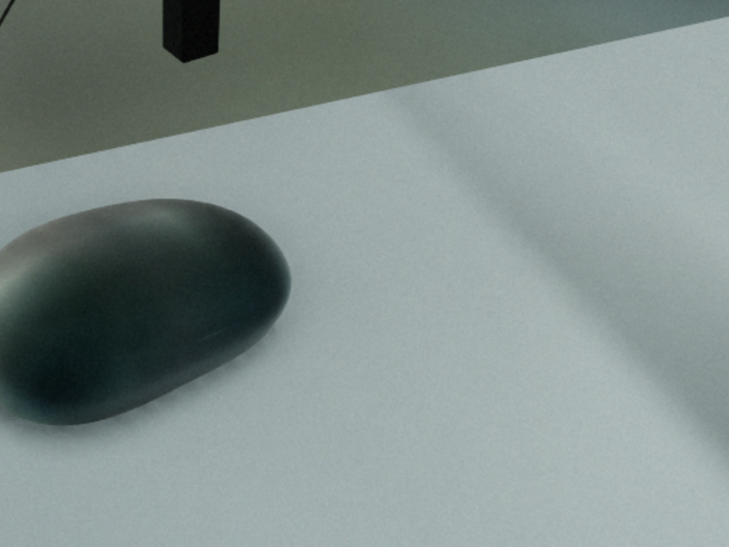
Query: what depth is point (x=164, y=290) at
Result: Point (x=164, y=290) sits about 33 cm away.
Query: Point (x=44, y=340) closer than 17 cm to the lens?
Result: no
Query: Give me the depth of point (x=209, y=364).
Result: Depth: 35 cm.
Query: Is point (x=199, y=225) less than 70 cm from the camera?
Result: yes
